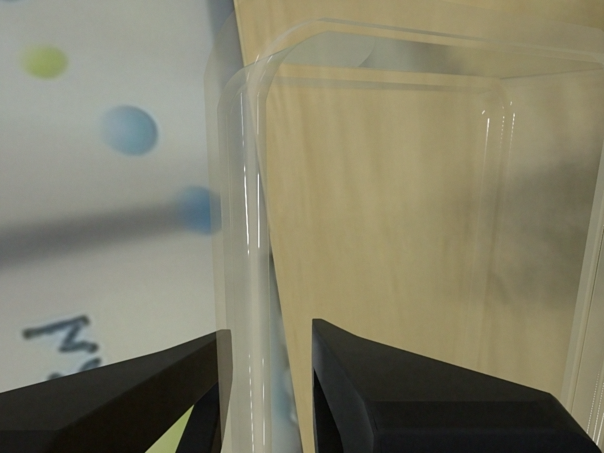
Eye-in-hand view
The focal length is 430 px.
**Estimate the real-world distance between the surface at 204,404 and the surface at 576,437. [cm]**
8.1 cm

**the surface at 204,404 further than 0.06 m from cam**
yep

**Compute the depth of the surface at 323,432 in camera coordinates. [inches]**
3.6 in

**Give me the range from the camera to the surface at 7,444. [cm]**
3.7 cm

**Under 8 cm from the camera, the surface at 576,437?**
yep

